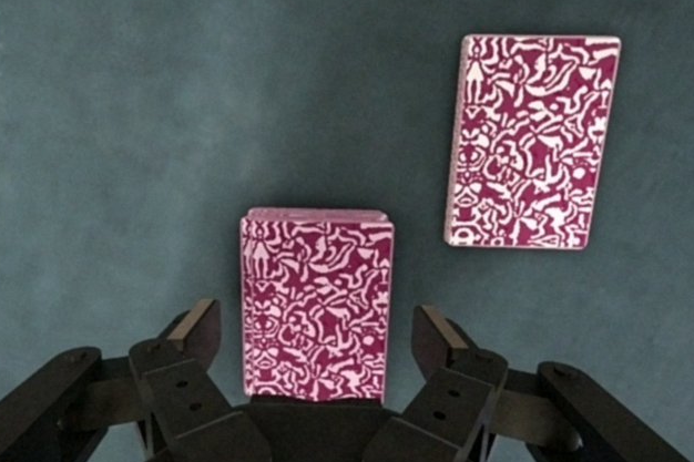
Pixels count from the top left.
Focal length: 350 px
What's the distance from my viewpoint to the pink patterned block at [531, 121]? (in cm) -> Along the camera's viewing axis, the pink patterned block at [531, 121] is 15.3 cm out.
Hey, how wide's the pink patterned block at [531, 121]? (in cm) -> The pink patterned block at [531, 121] has a width of 6.5 cm.
